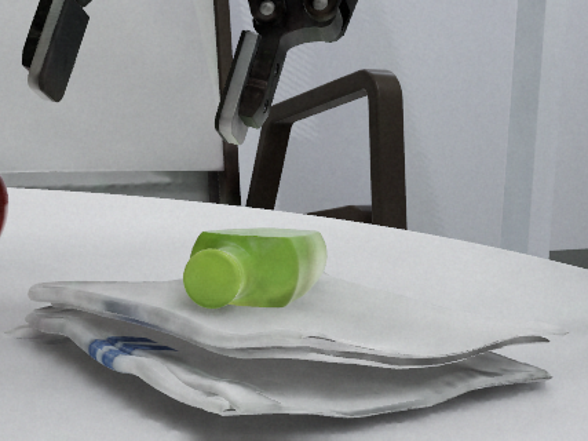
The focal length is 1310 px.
The actual distance between the white folded cloth located at (389, 346) and the spot at pixel (192, 62) is close to 1.409 m.
The range from the camera to the green bottle located at (254, 251) is 0.489 m.
Of the white folded cloth located at (389, 346) and the spot at pixel (112, 223), the one farther from the camera is the spot at pixel (112, 223).
The z-distance from the camera to the spot at pixel (394, 243) is 0.758 m.
The spot at pixel (285, 274) lies at roughly 0.494 m from the camera.
